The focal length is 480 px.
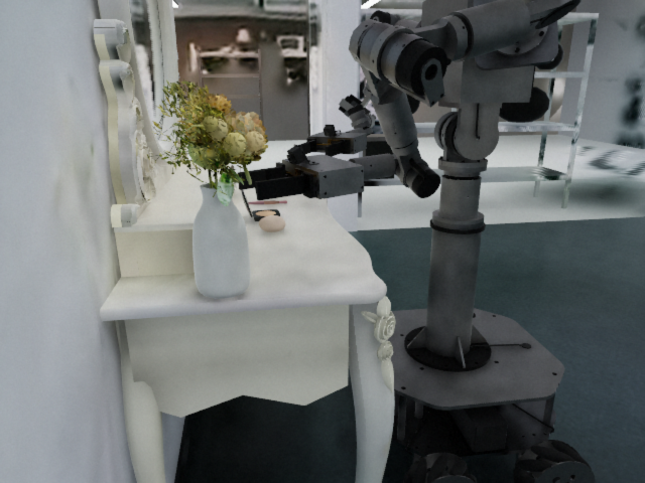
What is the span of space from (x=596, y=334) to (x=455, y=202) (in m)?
1.355

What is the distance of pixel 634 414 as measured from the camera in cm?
163.1

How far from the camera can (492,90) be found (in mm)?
1062

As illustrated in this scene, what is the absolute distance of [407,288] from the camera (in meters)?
2.628

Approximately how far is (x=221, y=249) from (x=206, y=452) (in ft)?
3.285

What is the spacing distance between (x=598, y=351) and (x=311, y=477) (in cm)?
135.6

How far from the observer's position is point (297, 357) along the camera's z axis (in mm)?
844

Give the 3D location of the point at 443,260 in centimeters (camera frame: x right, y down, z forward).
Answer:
(32.6, 5.0, 128.9)

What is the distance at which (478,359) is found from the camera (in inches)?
53.17

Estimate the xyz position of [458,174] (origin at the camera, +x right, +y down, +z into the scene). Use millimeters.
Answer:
(346, -171, 1224)

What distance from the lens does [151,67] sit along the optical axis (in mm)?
1121

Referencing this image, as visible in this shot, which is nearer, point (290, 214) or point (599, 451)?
point (290, 214)

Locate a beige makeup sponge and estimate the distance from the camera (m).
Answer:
(274, 226), 1.085 m

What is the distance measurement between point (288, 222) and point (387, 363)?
1.494ft

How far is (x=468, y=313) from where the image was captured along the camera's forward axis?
4.376ft

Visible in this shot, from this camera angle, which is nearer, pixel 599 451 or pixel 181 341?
pixel 181 341

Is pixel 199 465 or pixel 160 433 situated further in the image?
pixel 199 465

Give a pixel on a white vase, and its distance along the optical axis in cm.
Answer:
[212, 242], 72.5 cm

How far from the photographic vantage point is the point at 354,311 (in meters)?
0.829
